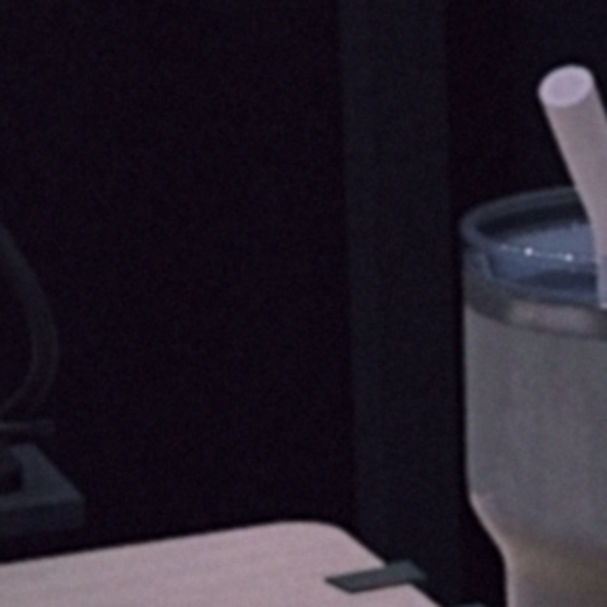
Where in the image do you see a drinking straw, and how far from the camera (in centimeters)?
(589, 124), 47.9 centimeters

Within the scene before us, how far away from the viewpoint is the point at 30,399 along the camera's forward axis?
3.472 feet

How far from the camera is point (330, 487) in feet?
8.473

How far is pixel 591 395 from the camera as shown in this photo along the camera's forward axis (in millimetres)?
501

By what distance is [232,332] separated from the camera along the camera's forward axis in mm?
2531

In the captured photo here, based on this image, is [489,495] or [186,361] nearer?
[489,495]

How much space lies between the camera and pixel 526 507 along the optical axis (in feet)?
1.701

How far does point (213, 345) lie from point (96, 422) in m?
0.147

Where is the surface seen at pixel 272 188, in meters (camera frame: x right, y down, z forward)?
(-0.032, -0.119, 2.510)

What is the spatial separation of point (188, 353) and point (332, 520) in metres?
0.248

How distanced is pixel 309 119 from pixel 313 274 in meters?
0.163

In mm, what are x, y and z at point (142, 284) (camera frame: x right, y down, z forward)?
(-163, -19, 2471)

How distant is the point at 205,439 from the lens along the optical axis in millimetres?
2537

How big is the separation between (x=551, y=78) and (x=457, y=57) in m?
2.054

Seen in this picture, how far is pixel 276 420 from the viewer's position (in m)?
2.558

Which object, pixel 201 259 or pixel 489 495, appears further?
pixel 201 259

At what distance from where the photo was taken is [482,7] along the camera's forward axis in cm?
250.9
